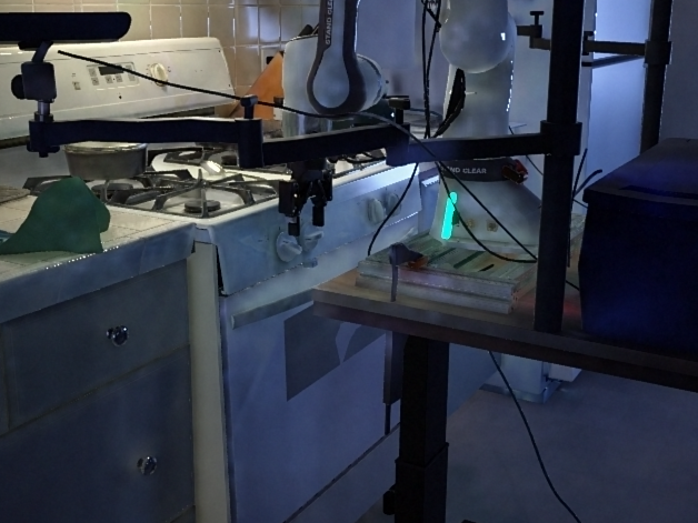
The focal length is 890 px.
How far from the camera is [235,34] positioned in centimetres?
247.5

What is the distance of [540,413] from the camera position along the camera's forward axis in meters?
2.86

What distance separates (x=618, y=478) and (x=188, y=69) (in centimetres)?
159.3

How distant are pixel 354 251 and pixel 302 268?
7.50 inches

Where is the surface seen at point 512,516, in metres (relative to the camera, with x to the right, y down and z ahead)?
(0.421, 0.655, 2.296)

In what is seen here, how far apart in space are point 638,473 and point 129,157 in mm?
1665

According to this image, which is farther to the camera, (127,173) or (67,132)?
(127,173)

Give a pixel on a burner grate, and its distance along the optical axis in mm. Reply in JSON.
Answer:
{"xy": [161, 191], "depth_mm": 1723}

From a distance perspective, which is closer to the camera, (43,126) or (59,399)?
(43,126)

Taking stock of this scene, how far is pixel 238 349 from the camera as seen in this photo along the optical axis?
5.078 feet

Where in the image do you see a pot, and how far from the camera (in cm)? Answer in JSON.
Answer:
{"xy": [101, 169], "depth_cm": 170.7}

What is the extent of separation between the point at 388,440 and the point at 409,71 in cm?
127.9

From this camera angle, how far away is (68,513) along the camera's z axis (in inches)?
52.56

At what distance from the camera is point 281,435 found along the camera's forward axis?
1700mm

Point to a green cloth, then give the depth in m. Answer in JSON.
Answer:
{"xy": [55, 217], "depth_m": 1.290}

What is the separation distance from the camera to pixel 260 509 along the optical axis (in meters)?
1.67

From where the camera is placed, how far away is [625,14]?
283.7 cm

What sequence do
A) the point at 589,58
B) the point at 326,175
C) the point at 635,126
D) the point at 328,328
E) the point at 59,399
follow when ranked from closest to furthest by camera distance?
the point at 59,399 < the point at 326,175 < the point at 328,328 < the point at 589,58 < the point at 635,126

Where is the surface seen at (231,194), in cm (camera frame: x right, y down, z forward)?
(-23.3, -13.3, 178.6)

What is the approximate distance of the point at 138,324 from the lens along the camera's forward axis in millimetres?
1404
